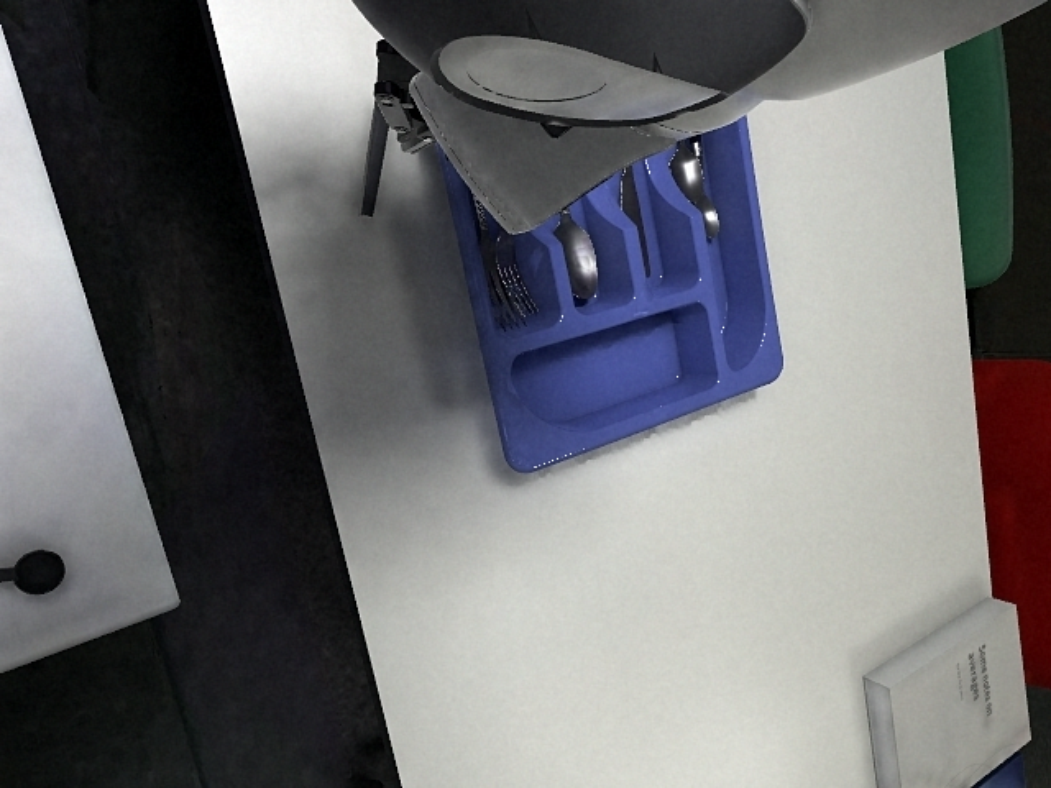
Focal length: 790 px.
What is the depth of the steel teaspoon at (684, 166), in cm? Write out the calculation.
Real size ≈ 4.4 cm
Opposite edges: (676, 151), (699, 196)
Apparent size = sqrt((699 - 676)^2 + (196 - 151)^2) = 51 px
Distance from the camera = focal length * real size / apparent size = 790 * 4.4 / 51 = 68.2 cm
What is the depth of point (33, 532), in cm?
44.2
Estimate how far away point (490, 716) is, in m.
0.62
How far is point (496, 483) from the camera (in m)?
0.61
